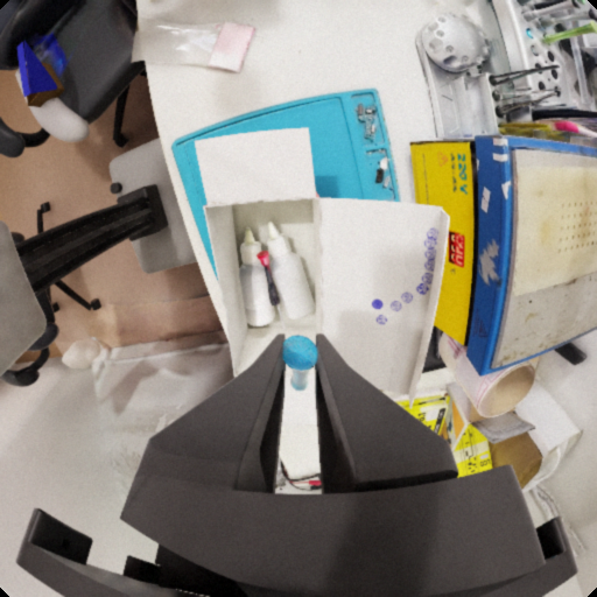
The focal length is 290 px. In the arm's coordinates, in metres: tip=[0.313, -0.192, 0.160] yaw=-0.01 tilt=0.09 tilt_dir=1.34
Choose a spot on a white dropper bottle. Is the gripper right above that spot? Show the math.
White dropper bottle: at (302, 306)
Where the gripper would land: (298, 228)
Offset right in the image ≈ 0.004 m
Offset up in the image ≈ -0.079 m
Image right, in the arm's axes = (cos(yaw), sin(yaw)) = (cos(-0.01), sin(-0.01)) = (1.000, -0.010)
Image up, in the arm's axes = (-sin(yaw), cos(yaw)) = (0.010, 1.000)
Move = offset right * image right + offset up * image up = 0.004 * (1.000, -0.010) + (-0.079) * (0.010, 1.000) = (0.003, -0.079) m
New position = tip + move = (0.313, -0.192) + (0.003, -0.079) = (0.316, -0.271) m
Length of the move = sqrt(0.003^2 + (-0.079)^2) = 0.079 m
Lined up (within 0.02 m)? 0.079 >= 0.02, so no
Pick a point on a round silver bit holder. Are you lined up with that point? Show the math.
Round silver bit holder: at (470, 44)
Where the gripper would land: (298, 228)
Offset right in the image ≈ 0.175 m
Offset up in the image ≈ 0.225 m
Image right, in the arm's axes = (cos(yaw), sin(yaw)) = (cos(-0.01), sin(-0.01)) = (1.000, -0.010)
Image up, in the arm's axes = (-sin(yaw), cos(yaw)) = (0.010, 1.000)
Move = offset right * image right + offset up * image up = 0.175 * (1.000, -0.010) + 0.225 * (0.010, 1.000) = (0.177, 0.223) m
New position = tip + move = (0.313, -0.192) + (0.177, 0.223) = (0.490, 0.031) m
Length of the move = sqrt(0.177^2 + 0.223^2) = 0.285 m
Lined up (within 0.02 m)? 0.285 >= 0.02, so no
